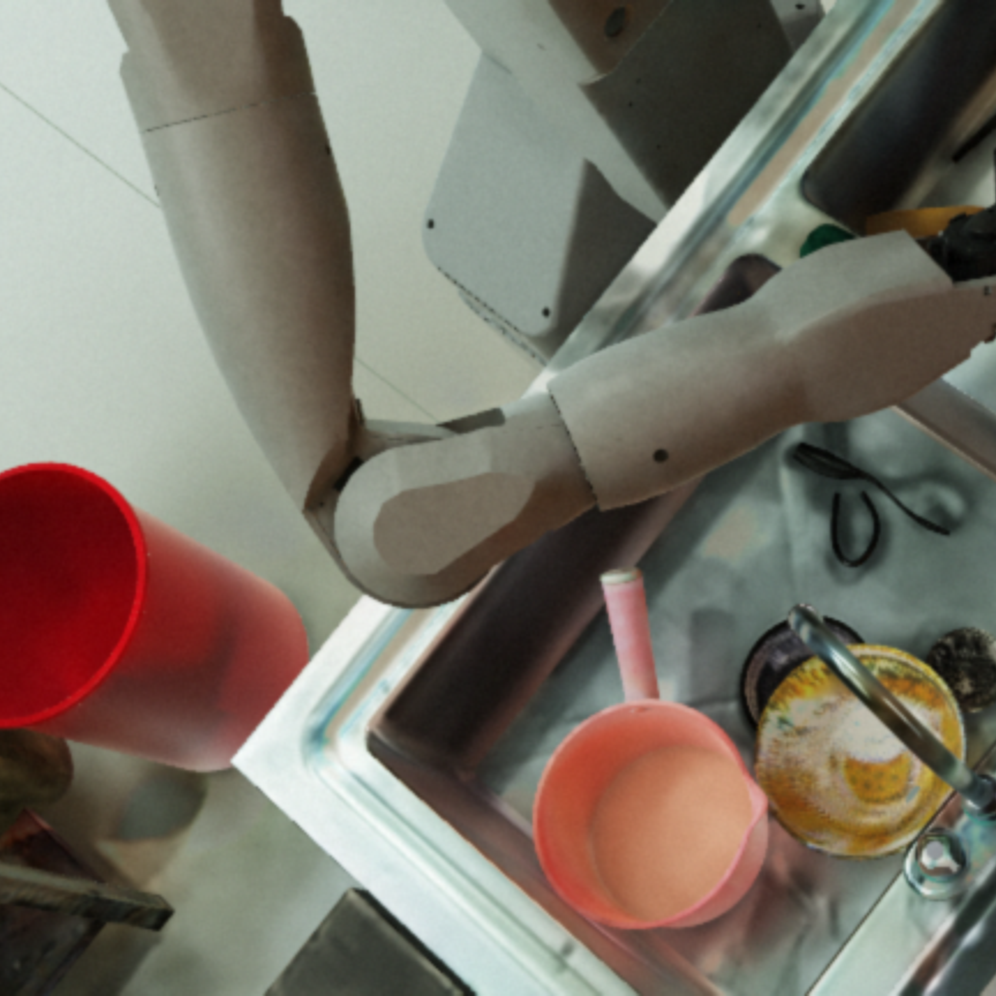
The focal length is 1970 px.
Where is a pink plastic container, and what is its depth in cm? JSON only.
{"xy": [612, 821], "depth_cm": 164.7}
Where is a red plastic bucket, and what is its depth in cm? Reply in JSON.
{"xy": [160, 612], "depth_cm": 209.5}
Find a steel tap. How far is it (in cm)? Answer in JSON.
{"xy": [985, 812], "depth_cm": 135.4}
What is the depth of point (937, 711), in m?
1.599
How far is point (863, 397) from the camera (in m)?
1.342
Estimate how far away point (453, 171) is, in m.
2.097
